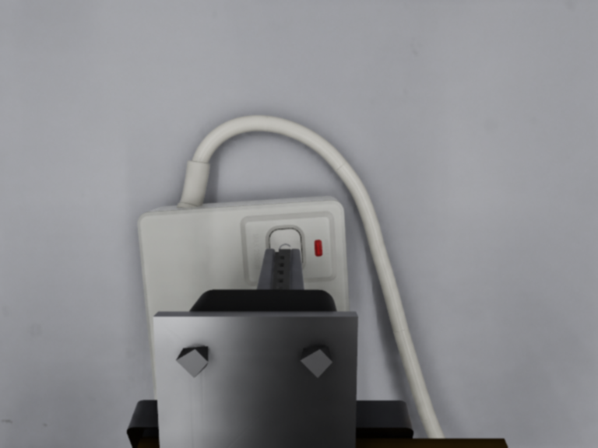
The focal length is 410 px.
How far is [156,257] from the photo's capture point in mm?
174

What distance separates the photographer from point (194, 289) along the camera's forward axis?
0.574 ft

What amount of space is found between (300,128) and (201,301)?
135 mm

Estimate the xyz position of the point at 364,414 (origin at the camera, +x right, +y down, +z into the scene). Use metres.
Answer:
(0.013, 0.039, 0.083)

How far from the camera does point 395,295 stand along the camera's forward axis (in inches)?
7.44

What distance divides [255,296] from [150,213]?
0.393 feet

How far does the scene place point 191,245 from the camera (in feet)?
0.569

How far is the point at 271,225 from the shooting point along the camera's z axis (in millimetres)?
171

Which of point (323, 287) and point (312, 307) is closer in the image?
point (312, 307)

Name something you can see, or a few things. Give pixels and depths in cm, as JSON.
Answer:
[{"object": "white power cord", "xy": [383, 269], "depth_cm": 19.0}]

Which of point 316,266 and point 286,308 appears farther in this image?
point 316,266

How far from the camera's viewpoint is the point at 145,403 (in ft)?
0.280

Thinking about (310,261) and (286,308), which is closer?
(286,308)

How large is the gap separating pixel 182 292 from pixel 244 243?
0.111 feet

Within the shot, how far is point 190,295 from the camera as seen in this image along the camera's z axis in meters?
0.175

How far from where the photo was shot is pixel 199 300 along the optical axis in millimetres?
67

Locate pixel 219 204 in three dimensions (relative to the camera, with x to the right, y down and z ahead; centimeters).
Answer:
(-3.6, -0.9, 18.8)
